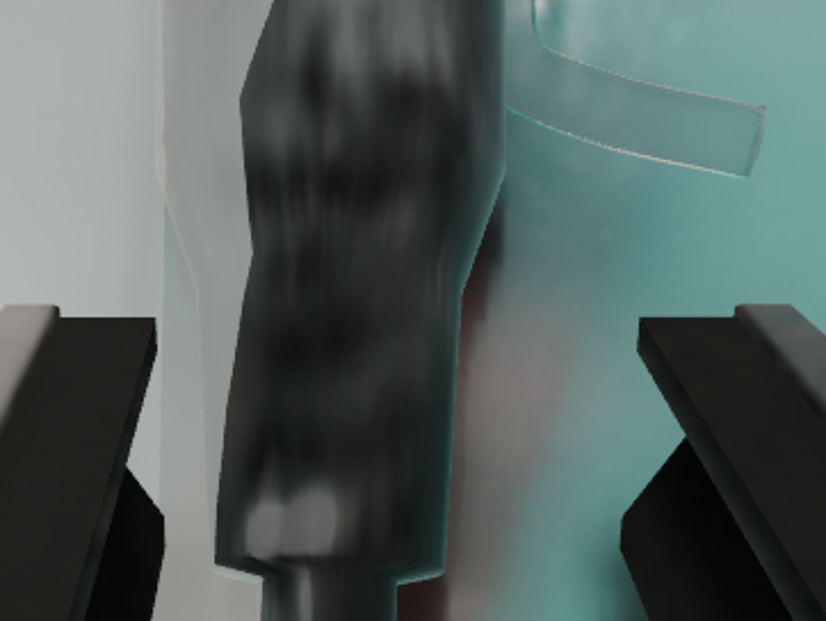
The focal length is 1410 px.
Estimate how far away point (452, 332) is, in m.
0.13
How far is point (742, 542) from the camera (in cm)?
9.6
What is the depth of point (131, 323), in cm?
10.7
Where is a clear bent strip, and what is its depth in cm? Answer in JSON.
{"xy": [592, 106], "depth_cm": 13.7}
